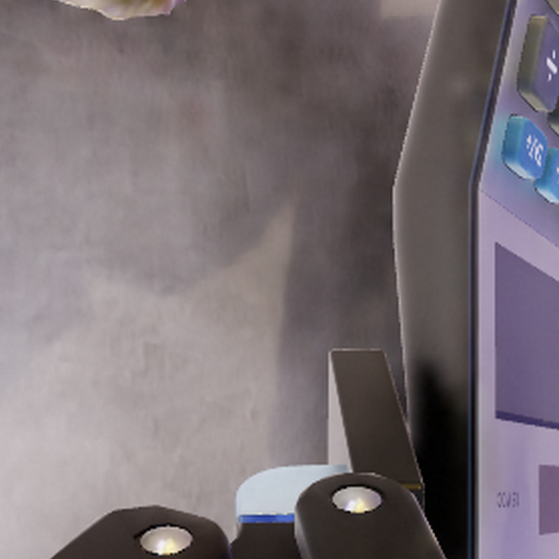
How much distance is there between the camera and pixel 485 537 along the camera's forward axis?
164 millimetres

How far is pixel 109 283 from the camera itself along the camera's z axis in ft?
0.596

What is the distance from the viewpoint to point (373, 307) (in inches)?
8.73

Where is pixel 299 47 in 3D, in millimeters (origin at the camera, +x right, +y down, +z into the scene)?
(3, -38, 220)

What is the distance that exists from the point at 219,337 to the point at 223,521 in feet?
0.086

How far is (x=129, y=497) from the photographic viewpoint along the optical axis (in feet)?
0.583

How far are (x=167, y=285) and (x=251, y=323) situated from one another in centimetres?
1.7

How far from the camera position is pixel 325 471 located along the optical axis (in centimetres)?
14.3

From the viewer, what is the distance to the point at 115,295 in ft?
0.597

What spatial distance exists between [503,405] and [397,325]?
0.052 meters

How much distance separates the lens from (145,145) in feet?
0.626

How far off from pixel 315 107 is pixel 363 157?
0.52 inches

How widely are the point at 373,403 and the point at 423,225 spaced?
0.090ft

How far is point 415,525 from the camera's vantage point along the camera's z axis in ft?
0.400

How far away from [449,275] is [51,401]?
53 mm

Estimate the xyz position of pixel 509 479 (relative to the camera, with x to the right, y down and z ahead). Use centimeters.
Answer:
(3.0, 2.6, 17.6)

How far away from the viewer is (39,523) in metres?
0.167

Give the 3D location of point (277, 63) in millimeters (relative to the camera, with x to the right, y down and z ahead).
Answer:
(0, -35, 215)
